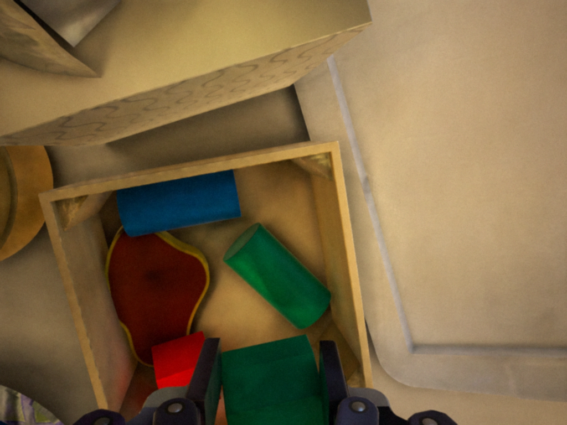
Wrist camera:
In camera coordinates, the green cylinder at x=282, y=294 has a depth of 22 cm.
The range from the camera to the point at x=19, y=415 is 21 cm.
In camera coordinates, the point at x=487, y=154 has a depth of 20 cm.
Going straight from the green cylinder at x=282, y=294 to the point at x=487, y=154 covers 12 cm.
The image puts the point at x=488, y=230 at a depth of 21 cm.
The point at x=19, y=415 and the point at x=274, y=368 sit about 14 cm from each other.
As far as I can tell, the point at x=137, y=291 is 23 cm from the camera.
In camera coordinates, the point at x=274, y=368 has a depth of 16 cm.
